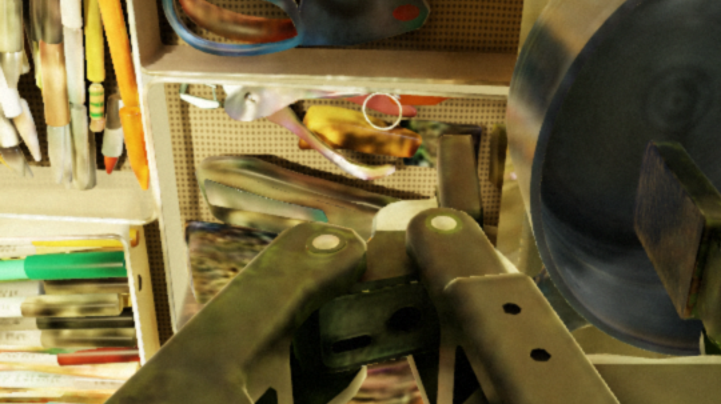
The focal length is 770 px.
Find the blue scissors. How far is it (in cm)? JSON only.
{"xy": [323, 10], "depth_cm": 36.8}
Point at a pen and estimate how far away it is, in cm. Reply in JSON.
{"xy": [54, 114], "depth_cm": 36.0}
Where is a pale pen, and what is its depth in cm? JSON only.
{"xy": [68, 6], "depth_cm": 33.7}
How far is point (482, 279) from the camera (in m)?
0.10
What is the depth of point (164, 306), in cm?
46.1
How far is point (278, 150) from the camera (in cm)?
42.5
